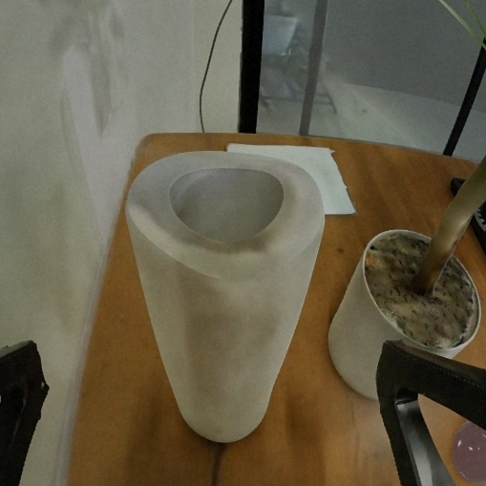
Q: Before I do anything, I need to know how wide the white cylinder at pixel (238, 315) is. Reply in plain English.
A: The breadth of the white cylinder at pixel (238, 315) is about 6.9 cm.
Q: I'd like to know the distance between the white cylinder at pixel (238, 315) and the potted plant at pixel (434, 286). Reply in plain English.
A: In the real scene, the white cylinder at pixel (238, 315) and the potted plant at pixel (434, 286) are separated by 18.9 cm, point to point.
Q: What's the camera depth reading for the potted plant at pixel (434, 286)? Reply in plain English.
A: The depth of the potted plant at pixel (434, 286) is 23.5 cm.
